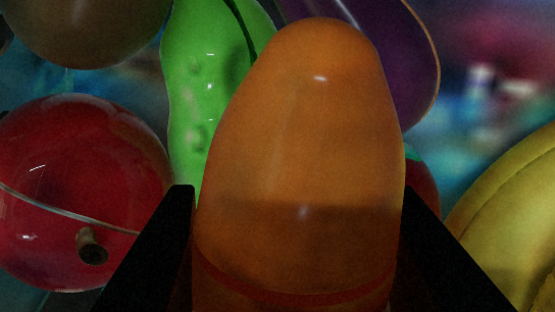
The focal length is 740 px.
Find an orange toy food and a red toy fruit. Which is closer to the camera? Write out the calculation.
Orange toy food: pixel (317, 104), depth: about 9.8 cm
Red toy fruit: pixel (73, 167), depth: about 17.9 cm
Comparison: 9.8 < 17.9
Closer to the camera: orange toy food
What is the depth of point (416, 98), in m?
0.181
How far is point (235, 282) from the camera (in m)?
0.115
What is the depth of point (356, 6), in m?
0.175
